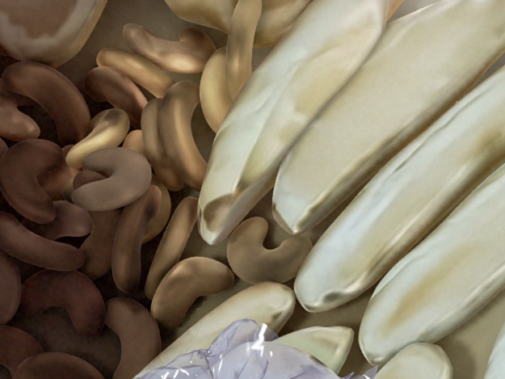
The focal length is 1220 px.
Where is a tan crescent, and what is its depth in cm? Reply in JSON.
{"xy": [182, 98], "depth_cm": 108.3}
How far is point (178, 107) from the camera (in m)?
1.072
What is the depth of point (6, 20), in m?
1.124
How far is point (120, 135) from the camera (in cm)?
108.0
